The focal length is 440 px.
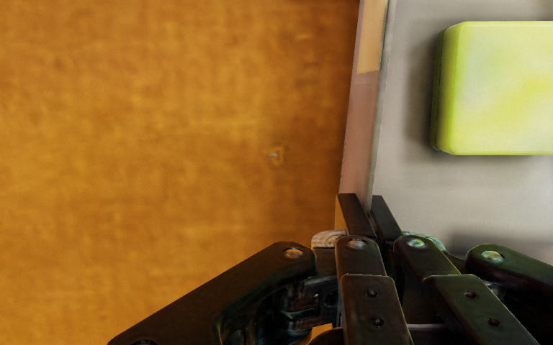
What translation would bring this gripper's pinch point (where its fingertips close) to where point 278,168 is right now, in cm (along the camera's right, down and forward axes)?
(-2.9, -2.0, 3.6)

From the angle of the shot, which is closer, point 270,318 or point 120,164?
point 270,318

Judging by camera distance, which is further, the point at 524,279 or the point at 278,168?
the point at 278,168

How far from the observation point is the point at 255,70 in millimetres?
194

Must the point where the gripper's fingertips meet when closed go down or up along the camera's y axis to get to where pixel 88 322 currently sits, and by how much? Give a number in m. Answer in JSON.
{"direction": "down", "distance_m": 0.056}

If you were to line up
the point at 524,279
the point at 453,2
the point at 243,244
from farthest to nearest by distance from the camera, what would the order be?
the point at 243,244
the point at 453,2
the point at 524,279

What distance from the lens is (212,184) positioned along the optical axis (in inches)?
8.05

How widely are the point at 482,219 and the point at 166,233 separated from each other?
14.6 centimetres

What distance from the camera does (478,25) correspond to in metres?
0.17

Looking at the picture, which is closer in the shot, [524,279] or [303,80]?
[524,279]

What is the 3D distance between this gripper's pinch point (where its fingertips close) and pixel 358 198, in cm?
1.3

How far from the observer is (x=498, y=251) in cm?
11.9

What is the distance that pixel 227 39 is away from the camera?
19.2 cm

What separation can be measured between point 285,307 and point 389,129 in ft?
0.35

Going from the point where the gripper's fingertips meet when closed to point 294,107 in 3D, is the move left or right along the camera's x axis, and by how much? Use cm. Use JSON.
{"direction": "left", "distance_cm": 2.1}

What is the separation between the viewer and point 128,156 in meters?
0.20

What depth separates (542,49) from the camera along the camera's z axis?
0.17m

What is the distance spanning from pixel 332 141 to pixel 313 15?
5.5 centimetres

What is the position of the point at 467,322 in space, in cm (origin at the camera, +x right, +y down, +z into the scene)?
(3.7, 2.9, 8.5)

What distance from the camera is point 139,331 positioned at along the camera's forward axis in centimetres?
8.7

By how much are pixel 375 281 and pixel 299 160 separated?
0.11 metres

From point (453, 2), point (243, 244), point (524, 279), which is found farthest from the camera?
point (243, 244)

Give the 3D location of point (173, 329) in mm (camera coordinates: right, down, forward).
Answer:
(-20, 31, 87)

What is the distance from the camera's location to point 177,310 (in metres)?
0.09

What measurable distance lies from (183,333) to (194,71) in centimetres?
13.4

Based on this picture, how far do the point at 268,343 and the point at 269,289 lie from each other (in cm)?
2.1

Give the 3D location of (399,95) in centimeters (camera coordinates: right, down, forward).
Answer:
(5.3, -3.3, 19.2)
